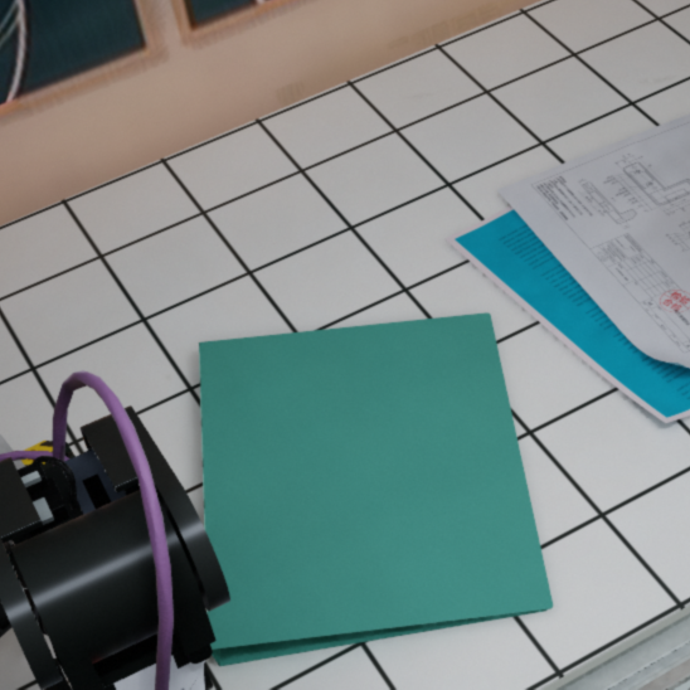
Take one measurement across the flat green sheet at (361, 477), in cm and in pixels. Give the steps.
Actual span ≈ 24.0 cm
Edges: (204, 505), (519, 451)
Span in pixels = √((519 − 204)² + (505 − 451)²) = 320 px
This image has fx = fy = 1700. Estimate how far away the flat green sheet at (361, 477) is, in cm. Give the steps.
Depth = focal length × actual span / span in pixels = 1700 × 24.0 / 320 = 127.5 cm
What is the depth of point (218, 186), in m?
1.567
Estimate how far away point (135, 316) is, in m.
1.448
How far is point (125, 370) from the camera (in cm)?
140.1
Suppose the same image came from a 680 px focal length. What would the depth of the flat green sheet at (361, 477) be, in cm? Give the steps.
Depth = focal length × actual span / span in pixels = 680 × 24.0 / 320 = 51.0 cm
